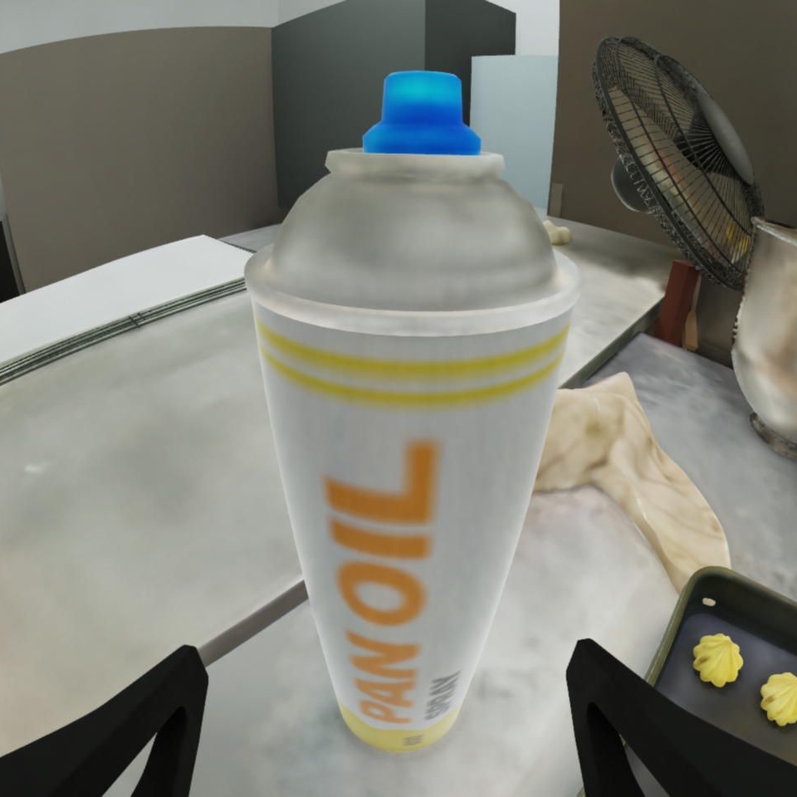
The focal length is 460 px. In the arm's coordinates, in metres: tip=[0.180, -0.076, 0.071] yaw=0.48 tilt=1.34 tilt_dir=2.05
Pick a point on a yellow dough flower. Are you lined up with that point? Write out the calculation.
Yellow dough flower: pixel (710, 654)
Where the gripper would land if lowered straight down: (388, 778)
Gap right in the picture ≈ 0.182 m
Gap up in the picture ≈ 0.038 m
Picture right, in the arm's axes = (cos(yaw), sin(yaw)) = (cos(0.48), sin(0.48)) = (0.887, 0.462)
Picture up, in the arm's axes = (-sin(yaw), cos(yaw)) = (-0.462, 0.887)
Move = gap right × picture right + gap up × picture up = 0.182 × (0.887, 0.462) + 0.038 × (-0.462, 0.887) = (0.144, 0.118) m
Goal = tip + move = (0.180, -0.076) + (0.144, 0.118) = (0.324, 0.042) m
Distance to move = √(0.144² + 0.118²) = 0.186 m
Lined up (within 0.02 m)? 0.186 ≥ 0.02, so no
